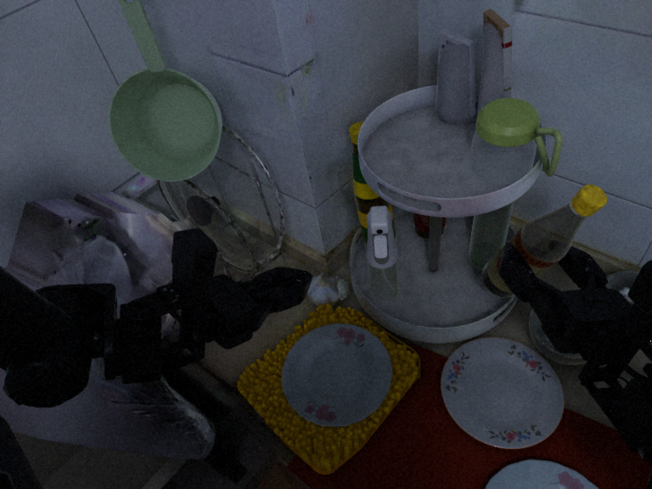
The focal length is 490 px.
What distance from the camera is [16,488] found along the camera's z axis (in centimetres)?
23.9

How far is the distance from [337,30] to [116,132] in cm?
35.0

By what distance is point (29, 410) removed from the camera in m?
0.775

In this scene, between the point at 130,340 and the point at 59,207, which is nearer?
the point at 130,340

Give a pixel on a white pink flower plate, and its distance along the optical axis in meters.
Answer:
(317,367), 0.785 meters

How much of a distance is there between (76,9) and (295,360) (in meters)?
0.626

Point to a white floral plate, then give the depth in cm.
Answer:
(479, 384), 73.9 cm

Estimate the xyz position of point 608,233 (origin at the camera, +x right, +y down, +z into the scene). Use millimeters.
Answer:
(456, -17, 791)

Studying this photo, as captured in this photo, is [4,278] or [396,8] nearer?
[4,278]

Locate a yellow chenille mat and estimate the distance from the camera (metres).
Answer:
[302,433], 0.709 metres

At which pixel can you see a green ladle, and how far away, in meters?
(148,115), 0.780 meters

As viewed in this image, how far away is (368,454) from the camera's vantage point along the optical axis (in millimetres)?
697

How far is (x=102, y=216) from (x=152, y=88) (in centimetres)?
22.1

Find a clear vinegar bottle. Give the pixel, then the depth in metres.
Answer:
(541,255), 0.617 metres

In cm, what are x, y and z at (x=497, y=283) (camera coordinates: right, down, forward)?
(24.8, 5.7, 71.1)

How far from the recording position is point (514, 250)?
0.639 metres

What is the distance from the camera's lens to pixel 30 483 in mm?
243

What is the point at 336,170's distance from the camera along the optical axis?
2.611 ft

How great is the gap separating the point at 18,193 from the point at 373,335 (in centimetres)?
60.7

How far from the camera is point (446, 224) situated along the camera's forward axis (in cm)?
93.7

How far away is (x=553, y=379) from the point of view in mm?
719

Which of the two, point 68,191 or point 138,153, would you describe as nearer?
point 138,153
